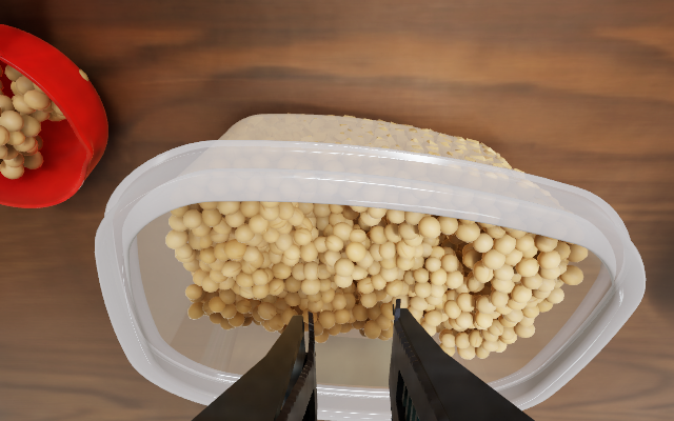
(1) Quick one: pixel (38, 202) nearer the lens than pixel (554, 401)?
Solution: yes
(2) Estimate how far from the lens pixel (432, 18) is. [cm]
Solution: 14
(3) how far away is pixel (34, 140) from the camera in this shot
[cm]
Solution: 14
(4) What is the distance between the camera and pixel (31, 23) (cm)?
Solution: 14
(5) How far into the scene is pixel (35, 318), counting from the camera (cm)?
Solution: 25
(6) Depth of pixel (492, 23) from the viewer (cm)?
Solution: 14
